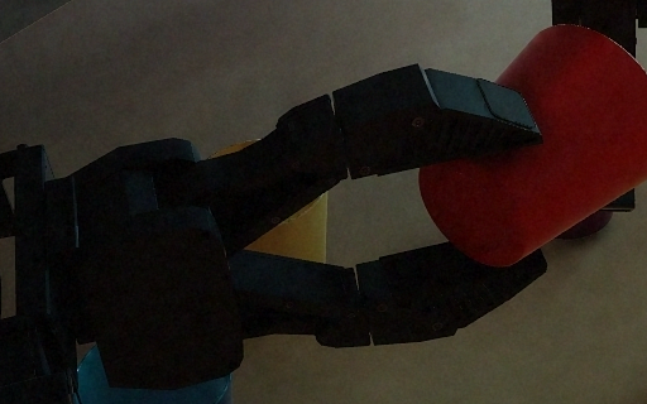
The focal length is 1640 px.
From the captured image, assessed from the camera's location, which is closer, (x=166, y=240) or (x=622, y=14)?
(x=166, y=240)

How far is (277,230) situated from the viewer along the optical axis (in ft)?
2.826

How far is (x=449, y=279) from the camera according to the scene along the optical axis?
0.659 meters

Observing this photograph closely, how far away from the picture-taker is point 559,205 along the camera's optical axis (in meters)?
0.629

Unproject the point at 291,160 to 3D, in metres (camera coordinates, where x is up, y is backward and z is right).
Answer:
(0.015, -0.600, -0.012)

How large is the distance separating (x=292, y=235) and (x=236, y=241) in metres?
0.252

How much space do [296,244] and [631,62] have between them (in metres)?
0.279

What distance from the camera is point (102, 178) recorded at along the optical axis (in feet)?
2.038

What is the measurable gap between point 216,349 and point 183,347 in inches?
0.50

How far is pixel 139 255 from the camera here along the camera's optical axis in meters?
0.595

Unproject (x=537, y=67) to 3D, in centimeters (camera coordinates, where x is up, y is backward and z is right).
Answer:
(5.4, -64.8, 8.5)

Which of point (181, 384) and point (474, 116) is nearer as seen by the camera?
point (474, 116)

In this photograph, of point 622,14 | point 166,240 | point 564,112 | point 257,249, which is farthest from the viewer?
point 257,249

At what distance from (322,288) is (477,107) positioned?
0.103 metres

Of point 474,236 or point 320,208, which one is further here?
point 320,208

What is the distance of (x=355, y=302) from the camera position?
0.658 metres

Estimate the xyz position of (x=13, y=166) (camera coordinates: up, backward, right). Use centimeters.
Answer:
(1.4, -64.9, -12.1)

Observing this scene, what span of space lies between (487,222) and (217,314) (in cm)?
11.0

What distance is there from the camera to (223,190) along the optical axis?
606 mm

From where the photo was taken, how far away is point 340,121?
605 mm

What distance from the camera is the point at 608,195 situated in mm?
650

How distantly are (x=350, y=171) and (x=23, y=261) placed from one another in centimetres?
12.3

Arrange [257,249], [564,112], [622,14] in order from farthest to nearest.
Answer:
[257,249], [622,14], [564,112]
